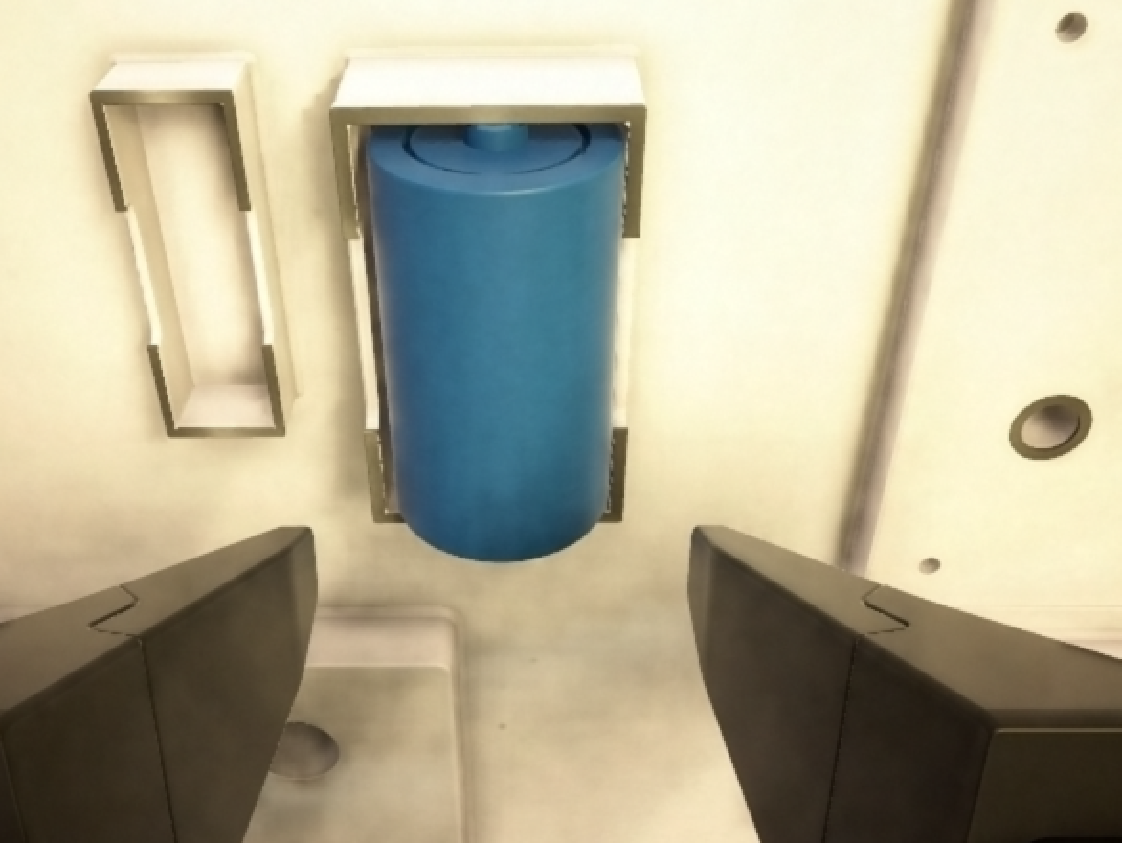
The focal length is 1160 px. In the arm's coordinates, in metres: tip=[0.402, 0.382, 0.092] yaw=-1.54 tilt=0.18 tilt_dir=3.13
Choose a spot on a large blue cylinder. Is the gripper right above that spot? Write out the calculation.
Large blue cylinder: pixel (535, 479)
Spot straight below the gripper: (504, 483)
Gap right in the picture ~ 0.004 m
Gap up in the picture ~ 0.000 m
Picture right, in the arm's axes = (cos(yaw), sin(yaw)) = (cos(-1.54), sin(-1.54)) = (0.031, -1.000)
Picture up, in the arm's axes = (-sin(yaw), cos(yaw)) = (1.000, 0.031)
Move = gap right * picture right + gap up * picture up = 0.004 * (0.031, -1.000) + 0.000 * (1.000, 0.031) = (0.000, -0.004) m
New position = tip + move = (0.402, 0.382) + (0.000, -0.004) = (0.402, 0.378) m
Length of the move = sqrt(0.000**2 + (-0.004)**2) = 0.004 m
Lined up (within 0.02 m)? 0.004 < 0.02, so yes
